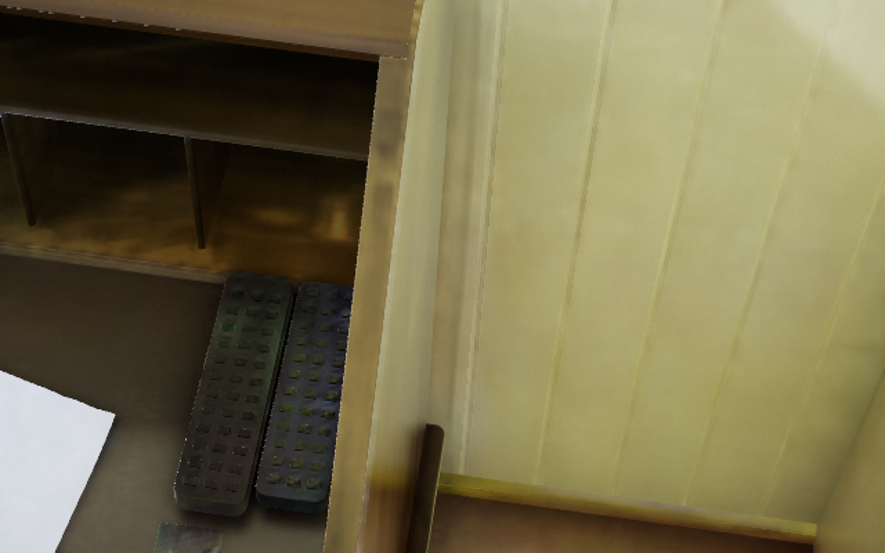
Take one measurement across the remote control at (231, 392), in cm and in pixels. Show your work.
Real size ≈ 4.8 cm
Edges: (199, 385), (270, 401)
Apparent size = sqrt((270 - 199)^2 + (401 - 385)^2) = 73 px
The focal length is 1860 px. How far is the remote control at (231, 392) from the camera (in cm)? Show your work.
Distance from the camera = focal length * real size / apparent size = 1860 * 4.8 / 73 = 122.3 cm
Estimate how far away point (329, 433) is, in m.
1.190
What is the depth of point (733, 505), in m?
2.059
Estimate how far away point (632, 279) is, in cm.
173.3
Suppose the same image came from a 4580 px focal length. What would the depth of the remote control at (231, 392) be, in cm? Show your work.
Distance from the camera = focal length * real size / apparent size = 4580 * 4.8 / 73 = 301.2 cm
